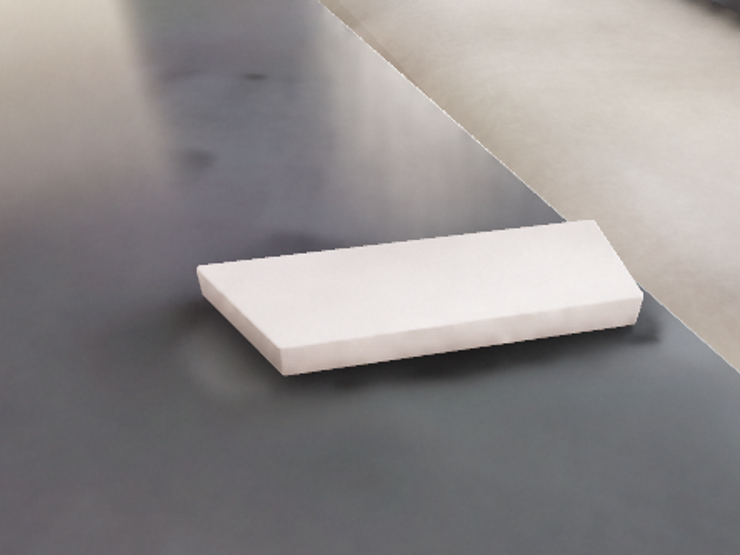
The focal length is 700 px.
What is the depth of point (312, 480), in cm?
11.1
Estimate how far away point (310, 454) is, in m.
0.115
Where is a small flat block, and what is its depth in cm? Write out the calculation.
Location: (505, 280)
Opposite edges: (230, 322), (629, 274)
Size in the image = √((629 − 230)² + (322 − 274)²) = 402 px
Actual size ≈ 7.7 cm
Depth = focal length × actual size / size in the image = 700 × 7.7 / 402 = 13.4 cm
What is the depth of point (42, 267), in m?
0.158
